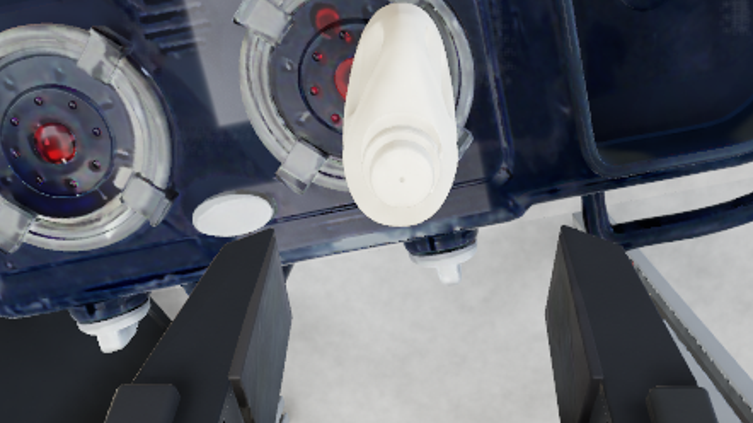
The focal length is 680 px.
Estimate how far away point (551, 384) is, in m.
0.864
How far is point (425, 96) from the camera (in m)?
0.152
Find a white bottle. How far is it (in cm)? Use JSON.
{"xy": [409, 186], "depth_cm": 14.0}
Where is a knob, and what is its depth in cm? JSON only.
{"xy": [123, 331], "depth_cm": 27.3}
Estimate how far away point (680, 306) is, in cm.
54.8
